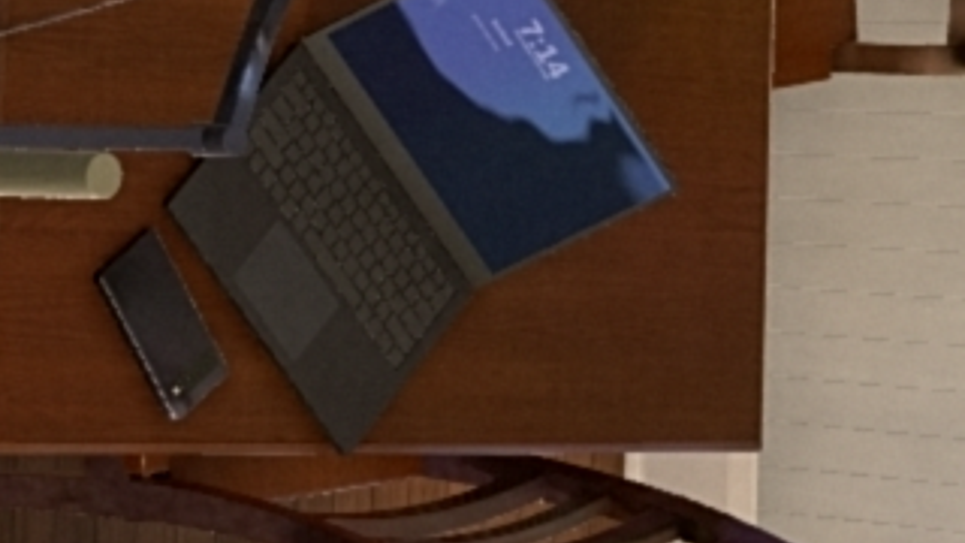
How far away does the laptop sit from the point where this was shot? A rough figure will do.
Approx. 16 feet.

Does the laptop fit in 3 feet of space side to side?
Yes.

